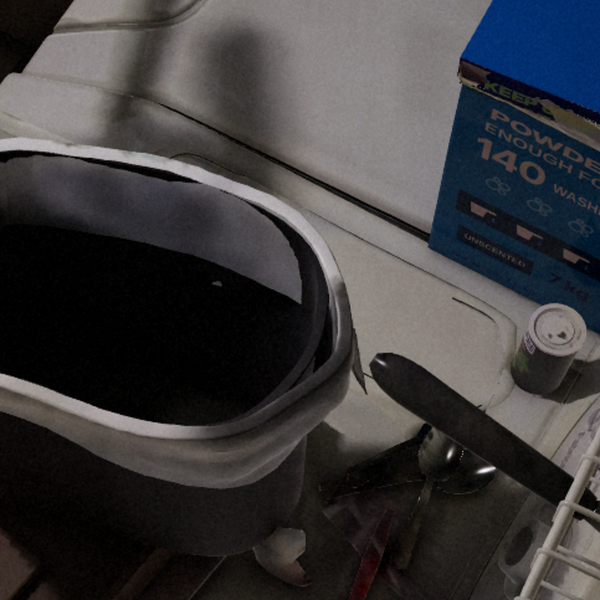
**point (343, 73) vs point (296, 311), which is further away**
Point (343, 73)

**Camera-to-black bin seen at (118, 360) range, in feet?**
5.5 ft

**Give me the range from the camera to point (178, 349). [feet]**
5.4 ft

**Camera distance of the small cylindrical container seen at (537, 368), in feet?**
5.6 ft

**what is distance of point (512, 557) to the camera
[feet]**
5.2 ft

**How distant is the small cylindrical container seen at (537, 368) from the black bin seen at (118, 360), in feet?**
1.0 ft

